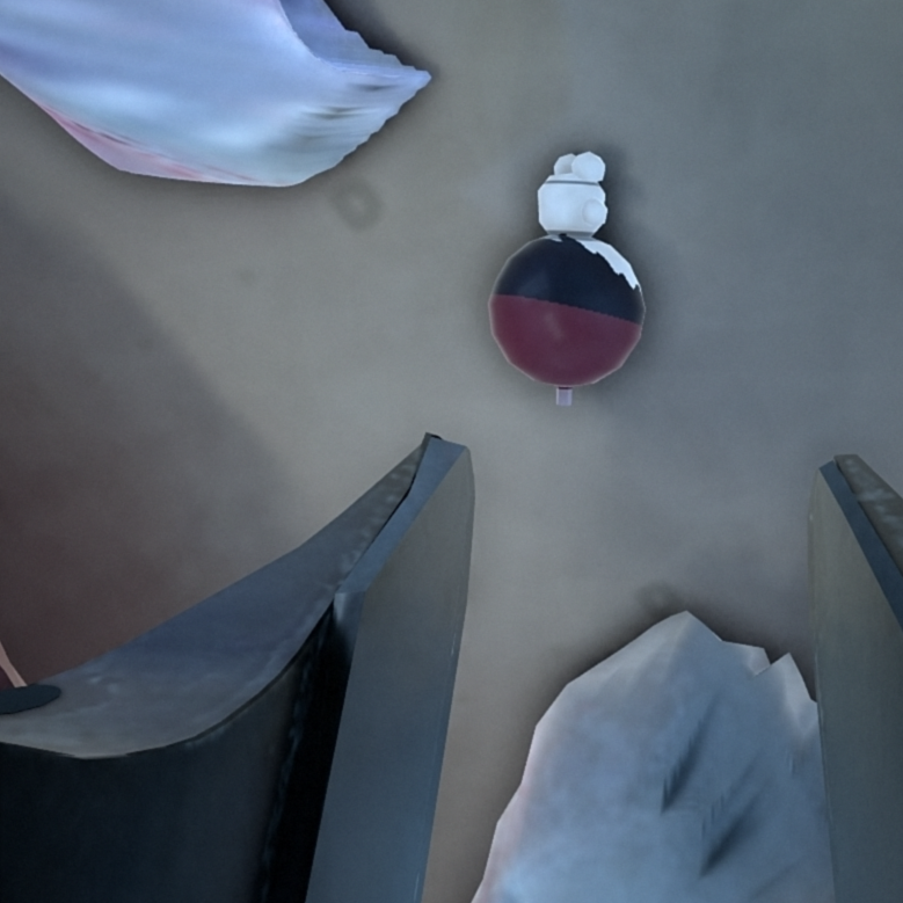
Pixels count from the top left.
With respect to the fingers, the figurine at column 546, row 321 is located on the left.
Compared with the jaws, point column 227, row 33 is off to the left.
The camera is separated from the figurine at column 546, row 321 by 0.165 meters.
The gripper's remaining advance to be level with point column 227, row 33 is 0.041 meters.
The approach depth from the fingertips to point column 595, row 320 is about 0.024 meters.
